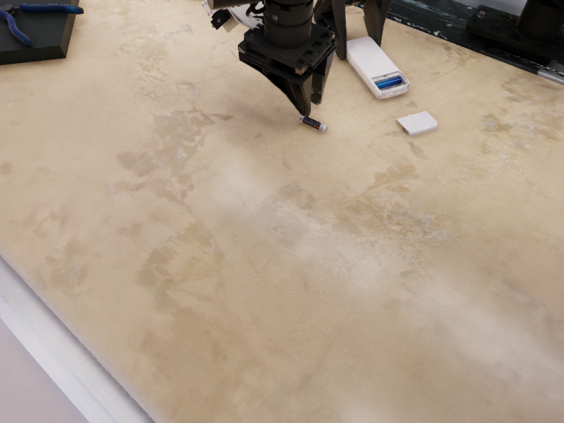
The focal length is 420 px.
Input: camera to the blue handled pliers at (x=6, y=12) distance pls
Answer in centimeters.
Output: 70.9 centimetres
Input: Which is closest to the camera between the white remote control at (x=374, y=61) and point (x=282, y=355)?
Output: point (x=282, y=355)
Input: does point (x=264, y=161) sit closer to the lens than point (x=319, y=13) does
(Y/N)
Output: Y
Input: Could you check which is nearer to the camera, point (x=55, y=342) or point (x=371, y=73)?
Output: point (x=55, y=342)
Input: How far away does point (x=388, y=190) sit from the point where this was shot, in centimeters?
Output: 52.7 centimetres
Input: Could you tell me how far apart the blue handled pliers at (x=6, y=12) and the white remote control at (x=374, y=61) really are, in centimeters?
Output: 63.3 centimetres
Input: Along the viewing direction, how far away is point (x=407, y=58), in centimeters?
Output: 68.5 centimetres
